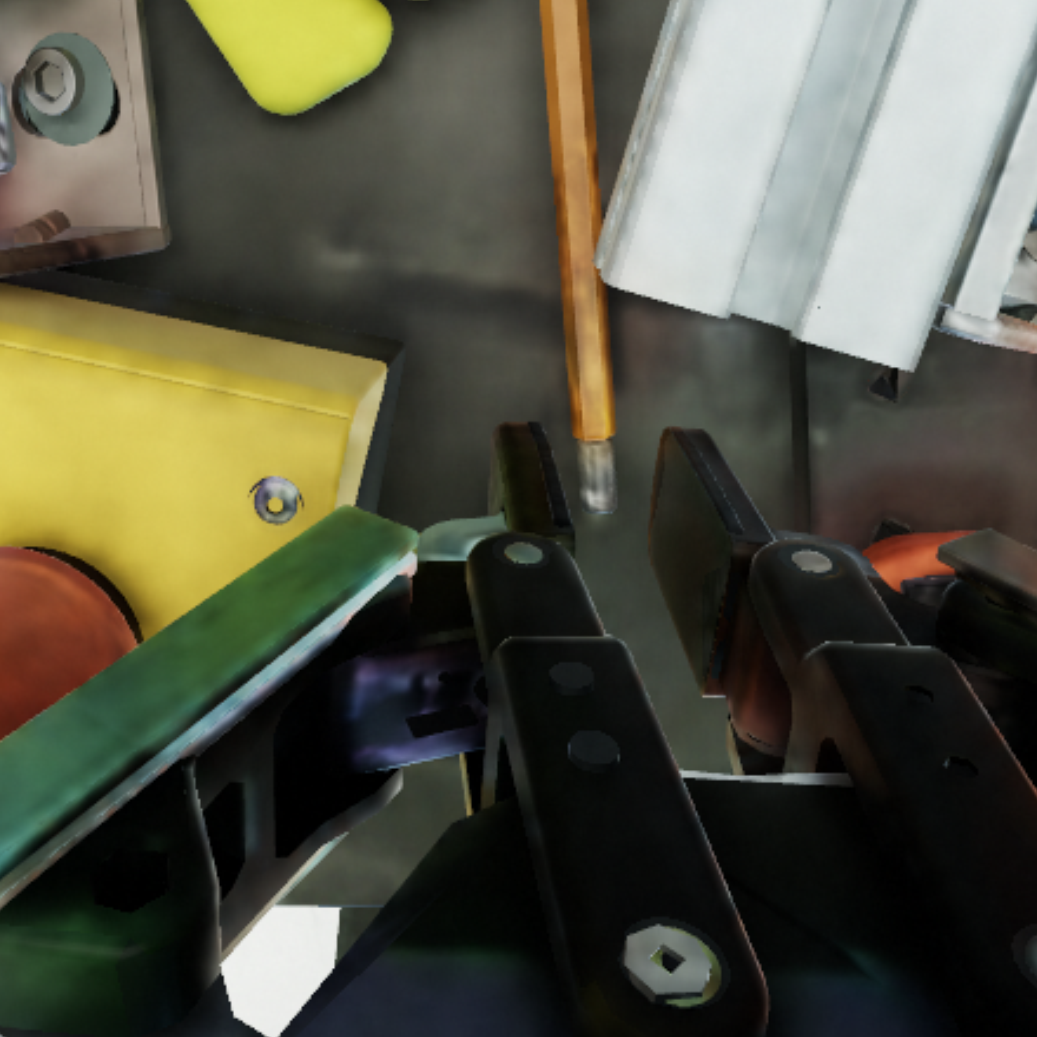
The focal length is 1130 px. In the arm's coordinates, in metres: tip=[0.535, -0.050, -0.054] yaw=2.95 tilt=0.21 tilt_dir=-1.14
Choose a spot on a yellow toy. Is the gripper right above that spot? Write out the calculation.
Yellow toy: pixel (293, 57)
Going straight down, the gripper lands at: (589, 453)
Offset right in the image ≈ -0.052 m
Offset up in the image ≈ 0.062 m
Image right, in the arm's axes = (cos(yaw), sin(yaw)) = (cos(2.95), sin(2.95)) = (-0.982, 0.190)
Image up, in the arm's axes = (-sin(yaw), cos(yaw)) = (-0.190, -0.982)
Move = offset right * image right + offset up * image up = -0.052 * (-0.982, 0.190) + 0.062 * (-0.190, -0.982) = (0.039, -0.071) m
Target = tip + move = (0.535, -0.050) + (0.039, -0.071) = (0.574, -0.121) m
Length of the move = sqrt(0.039^2 + (-0.071)^2) = 0.081 m
Lined up (within 0.02 m)? 0.081 >= 0.02, so no
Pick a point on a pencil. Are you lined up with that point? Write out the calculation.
Pencil: pixel (588, 347)
Going straight down, the gripper lands at: (589, 453)
Offset right in the image ≈ -0.001 m
Offset up in the image ≈ 0.018 m
Image right, in the arm's axes = (cos(yaw), sin(yaw)) = (cos(2.95), sin(2.95)) = (-0.982, 0.190)
Image up, in the arm's axes = (-sin(yaw), cos(yaw)) = (-0.190, -0.982)
Move = offset right * image right + offset up * image up = -0.001 * (-0.982, 0.190) + 0.018 * (-0.190, -0.982) = (-0.002, -0.018) m
Target = tip + move = (0.535, -0.050) + (-0.002, -0.018) = (0.533, -0.068) m
Length of the move = sqrt((-0.002)^2 + (-0.018)^2) = 0.018 m
Lined up (within 0.02 m)? 0.018 < 0.02, so yes
